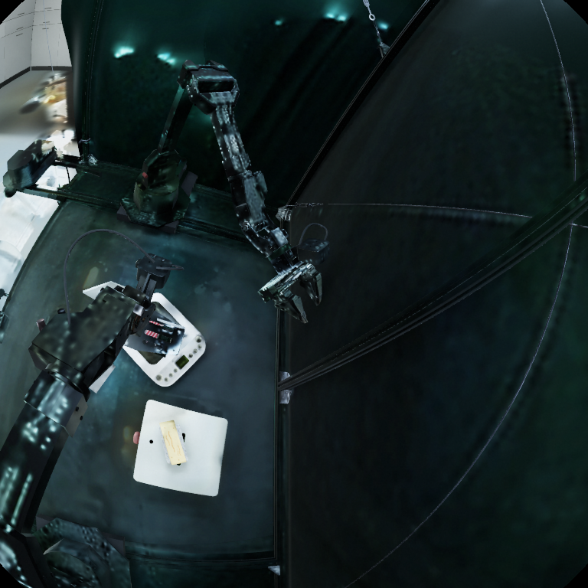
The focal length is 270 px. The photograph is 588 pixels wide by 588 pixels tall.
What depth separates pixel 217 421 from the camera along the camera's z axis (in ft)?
1.461

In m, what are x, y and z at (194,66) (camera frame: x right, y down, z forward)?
(-0.181, -0.413, 0.355)

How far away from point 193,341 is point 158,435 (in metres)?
0.234

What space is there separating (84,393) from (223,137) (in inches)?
17.63

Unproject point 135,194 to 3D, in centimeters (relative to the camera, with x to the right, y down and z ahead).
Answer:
(-44.2, -27.6, 64.3)

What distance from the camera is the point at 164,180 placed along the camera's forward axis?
0.647 m

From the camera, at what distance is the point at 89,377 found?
189 mm

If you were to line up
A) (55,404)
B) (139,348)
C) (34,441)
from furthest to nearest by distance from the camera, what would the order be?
(139,348), (55,404), (34,441)

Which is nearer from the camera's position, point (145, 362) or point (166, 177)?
point (145, 362)

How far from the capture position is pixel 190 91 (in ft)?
1.208

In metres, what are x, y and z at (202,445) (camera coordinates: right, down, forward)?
(-0.159, 0.265, 0.411)

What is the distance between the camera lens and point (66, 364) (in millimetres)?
166

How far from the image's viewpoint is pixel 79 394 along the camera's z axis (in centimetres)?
16.2

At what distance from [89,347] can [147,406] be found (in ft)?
0.886

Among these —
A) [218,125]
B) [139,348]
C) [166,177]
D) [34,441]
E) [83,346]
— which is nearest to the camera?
[34,441]

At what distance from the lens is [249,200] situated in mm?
484

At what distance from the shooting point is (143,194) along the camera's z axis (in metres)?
0.620

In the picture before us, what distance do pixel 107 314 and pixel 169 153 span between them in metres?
0.526

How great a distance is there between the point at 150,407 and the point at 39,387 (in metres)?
0.291

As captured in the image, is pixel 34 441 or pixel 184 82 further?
pixel 184 82

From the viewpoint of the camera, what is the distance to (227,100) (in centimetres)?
40.8

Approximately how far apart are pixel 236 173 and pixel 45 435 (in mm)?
472

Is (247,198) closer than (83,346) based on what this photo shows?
No
